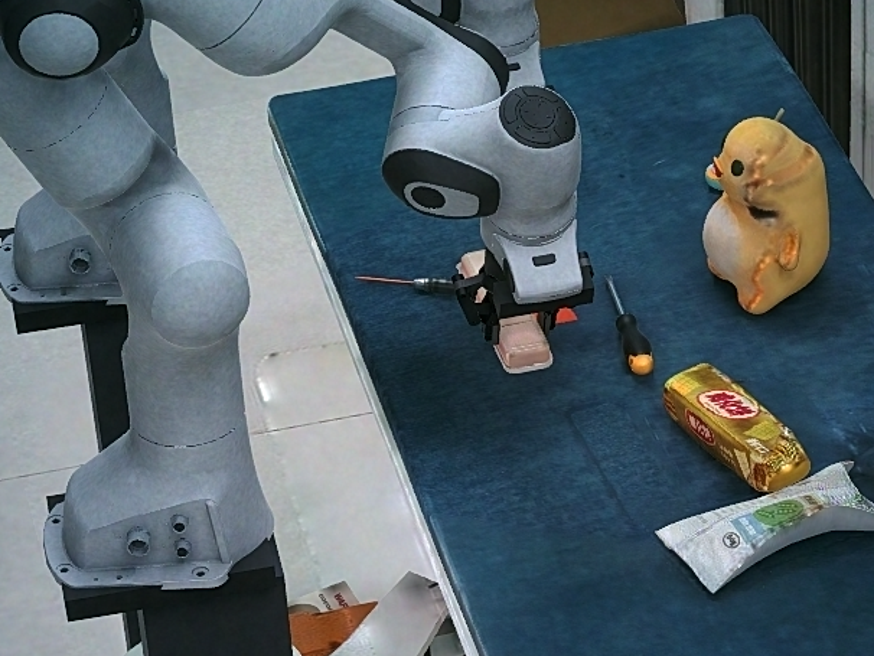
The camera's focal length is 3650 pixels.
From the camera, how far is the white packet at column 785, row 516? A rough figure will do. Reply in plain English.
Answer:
The camera is separated from the white packet at column 785, row 516 by 3.5 meters.
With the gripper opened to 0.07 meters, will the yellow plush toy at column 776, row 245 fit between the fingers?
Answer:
No
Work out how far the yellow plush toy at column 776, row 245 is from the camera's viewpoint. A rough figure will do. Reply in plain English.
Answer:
From the lens, the yellow plush toy at column 776, row 245 is about 3.8 meters away.
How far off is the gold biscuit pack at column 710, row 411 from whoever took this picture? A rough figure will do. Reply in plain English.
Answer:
Measured from the camera, the gold biscuit pack at column 710, row 411 is 3.6 meters away.
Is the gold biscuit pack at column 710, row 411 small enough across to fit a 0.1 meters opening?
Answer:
Yes
